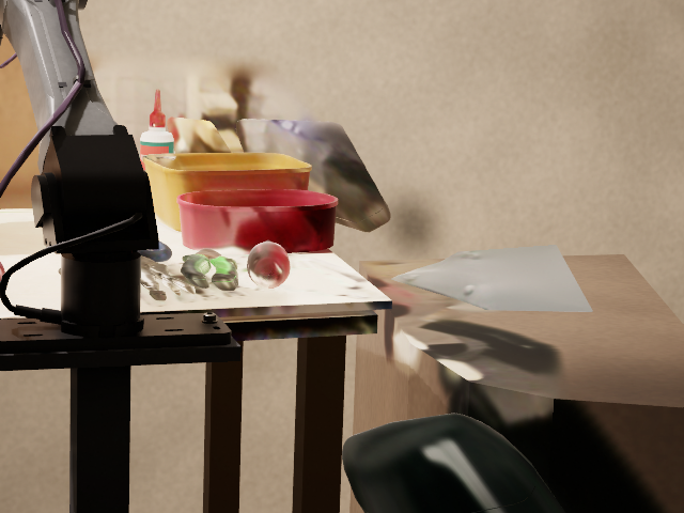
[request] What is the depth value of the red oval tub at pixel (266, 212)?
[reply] Seen from the camera, the red oval tub at pixel (266, 212) lies at a depth of 1.66 m.
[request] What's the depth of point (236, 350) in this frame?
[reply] By my estimate, point (236, 350) is 1.22 m from the camera.
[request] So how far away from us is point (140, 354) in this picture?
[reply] Along the camera's viewing axis, point (140, 354) is 1.20 m out.
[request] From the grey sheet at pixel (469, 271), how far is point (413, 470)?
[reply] A straight line from the grey sheet at pixel (469, 271) to point (413, 470) would be 0.36 m long.
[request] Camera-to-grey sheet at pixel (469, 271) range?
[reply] The grey sheet at pixel (469, 271) is at a depth of 1.72 m.
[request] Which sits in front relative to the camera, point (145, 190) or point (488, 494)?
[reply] From the camera's viewpoint, the closer of point (145, 190) and point (488, 494) is point (145, 190).
